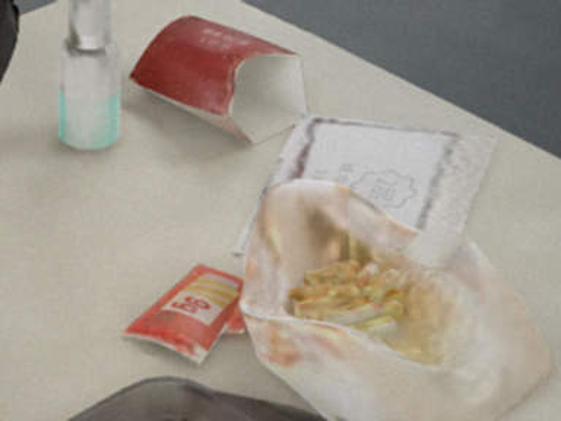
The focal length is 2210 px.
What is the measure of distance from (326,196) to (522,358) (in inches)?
5.73

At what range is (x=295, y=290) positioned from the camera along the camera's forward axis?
121.2 centimetres

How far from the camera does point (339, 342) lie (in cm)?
113.2

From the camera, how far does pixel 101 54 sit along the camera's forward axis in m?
1.368

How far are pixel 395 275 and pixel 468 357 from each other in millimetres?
64

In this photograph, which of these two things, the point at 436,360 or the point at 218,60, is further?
the point at 218,60

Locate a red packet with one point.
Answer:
(195, 315)

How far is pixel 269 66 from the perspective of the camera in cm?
145.7

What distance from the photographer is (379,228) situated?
1.262 meters

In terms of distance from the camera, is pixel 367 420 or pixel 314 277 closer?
pixel 367 420

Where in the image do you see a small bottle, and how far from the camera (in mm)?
(81,122), 1388 mm

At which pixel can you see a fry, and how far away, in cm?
(370, 285), 121.8 cm

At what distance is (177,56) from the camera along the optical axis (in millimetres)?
1442

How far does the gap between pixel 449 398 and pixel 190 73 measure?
35.3cm

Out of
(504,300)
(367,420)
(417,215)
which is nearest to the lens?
(367,420)

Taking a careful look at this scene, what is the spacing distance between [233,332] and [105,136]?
220mm

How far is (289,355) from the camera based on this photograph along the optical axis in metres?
1.145

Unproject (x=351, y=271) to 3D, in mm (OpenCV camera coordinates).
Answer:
(39, 33, 1223)

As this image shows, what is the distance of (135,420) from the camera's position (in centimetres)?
115.6

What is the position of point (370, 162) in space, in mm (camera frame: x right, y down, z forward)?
(57, -30, 1400)
